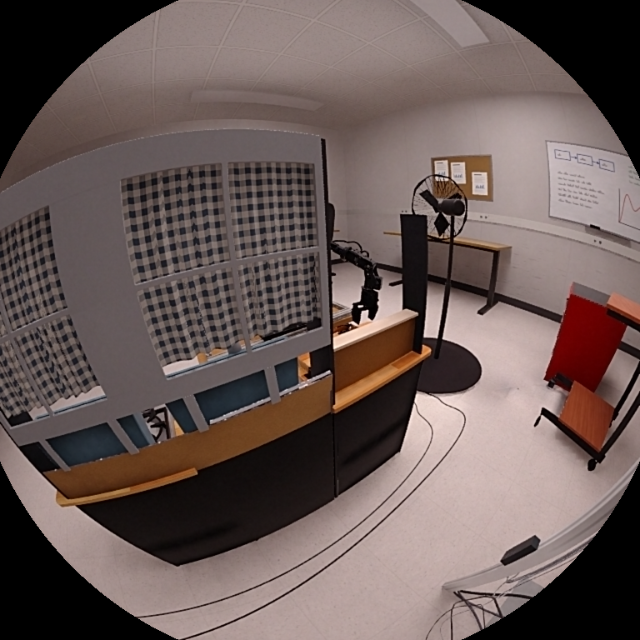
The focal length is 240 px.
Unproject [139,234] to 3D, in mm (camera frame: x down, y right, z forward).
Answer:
(-107, -225, 229)

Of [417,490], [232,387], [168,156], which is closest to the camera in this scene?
[168,156]

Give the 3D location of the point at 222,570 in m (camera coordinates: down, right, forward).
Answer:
(0.830, -0.322, 0.438)

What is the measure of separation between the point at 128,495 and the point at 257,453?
30.5 centimetres

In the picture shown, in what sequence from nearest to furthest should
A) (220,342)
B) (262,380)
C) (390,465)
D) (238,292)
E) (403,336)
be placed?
(238,292) < (220,342) < (262,380) < (403,336) < (390,465)

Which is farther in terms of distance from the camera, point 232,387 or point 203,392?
point 232,387

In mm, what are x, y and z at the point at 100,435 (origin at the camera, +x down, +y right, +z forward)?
(185, -351, 239)

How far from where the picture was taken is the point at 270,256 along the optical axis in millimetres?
324

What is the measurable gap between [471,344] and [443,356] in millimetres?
411

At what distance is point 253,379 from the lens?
0.379 meters

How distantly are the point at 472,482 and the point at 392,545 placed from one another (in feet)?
1.369

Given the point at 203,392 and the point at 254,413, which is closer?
the point at 203,392

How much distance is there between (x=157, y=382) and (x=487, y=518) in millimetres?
1099

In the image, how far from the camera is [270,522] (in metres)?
0.561

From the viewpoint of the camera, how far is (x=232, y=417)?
372 millimetres

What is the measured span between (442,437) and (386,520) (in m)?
0.492

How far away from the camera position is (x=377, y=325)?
58.6 cm

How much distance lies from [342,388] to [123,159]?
1.971 ft

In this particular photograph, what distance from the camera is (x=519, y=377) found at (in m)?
1.205

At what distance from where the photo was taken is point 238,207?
0.291 meters

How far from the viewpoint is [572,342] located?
0.923 metres

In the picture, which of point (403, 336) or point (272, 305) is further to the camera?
point (403, 336)

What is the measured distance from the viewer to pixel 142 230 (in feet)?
0.755
